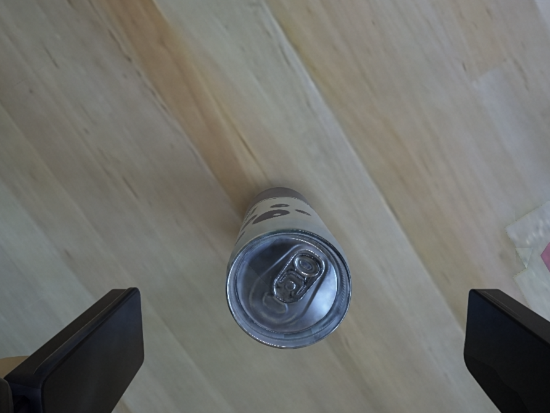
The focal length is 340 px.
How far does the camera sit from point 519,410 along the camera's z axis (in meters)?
0.07

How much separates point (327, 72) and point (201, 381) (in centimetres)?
26.9

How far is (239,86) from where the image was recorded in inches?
9.91

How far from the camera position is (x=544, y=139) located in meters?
0.26

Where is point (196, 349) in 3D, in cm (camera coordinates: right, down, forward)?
(-6.5, 11.8, 28.6)

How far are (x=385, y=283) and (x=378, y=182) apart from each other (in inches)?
3.25

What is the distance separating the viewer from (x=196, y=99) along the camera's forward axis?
0.830 feet

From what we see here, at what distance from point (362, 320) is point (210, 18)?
26.1 cm

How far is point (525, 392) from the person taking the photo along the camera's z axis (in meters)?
0.07

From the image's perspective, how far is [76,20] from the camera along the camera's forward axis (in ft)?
0.80

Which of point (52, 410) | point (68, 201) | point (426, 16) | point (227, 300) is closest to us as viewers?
point (52, 410)

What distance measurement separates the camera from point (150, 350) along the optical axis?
0.29 m

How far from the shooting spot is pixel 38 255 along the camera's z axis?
0.892ft

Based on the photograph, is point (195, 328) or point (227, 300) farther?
point (195, 328)

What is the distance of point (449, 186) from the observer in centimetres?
26.5

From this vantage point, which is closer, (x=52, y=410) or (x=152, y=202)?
(x=52, y=410)

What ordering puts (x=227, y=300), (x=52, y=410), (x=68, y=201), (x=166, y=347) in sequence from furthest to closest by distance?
(x=166, y=347) → (x=68, y=201) → (x=227, y=300) → (x=52, y=410)

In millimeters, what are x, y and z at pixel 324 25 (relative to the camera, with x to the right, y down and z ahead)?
(36, -132, 245)

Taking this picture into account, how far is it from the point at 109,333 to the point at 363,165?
0.731ft

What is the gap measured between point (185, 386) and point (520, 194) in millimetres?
314

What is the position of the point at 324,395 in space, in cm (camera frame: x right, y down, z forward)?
(4.3, 16.0, 29.4)

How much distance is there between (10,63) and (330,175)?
0.816 feet
